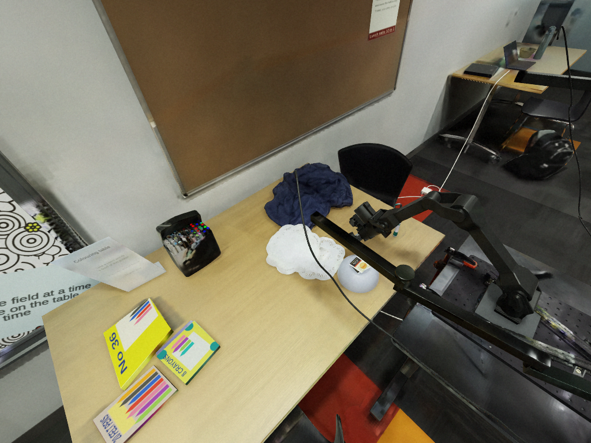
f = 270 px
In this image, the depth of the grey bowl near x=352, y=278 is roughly 1.04m.
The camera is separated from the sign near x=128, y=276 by 1.09m.
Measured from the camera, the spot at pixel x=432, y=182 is 2.68m away.
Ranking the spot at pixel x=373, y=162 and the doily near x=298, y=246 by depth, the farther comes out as the spot at pixel x=373, y=162.
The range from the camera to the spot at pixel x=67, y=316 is 1.05m.
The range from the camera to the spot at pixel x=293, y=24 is 1.21m.
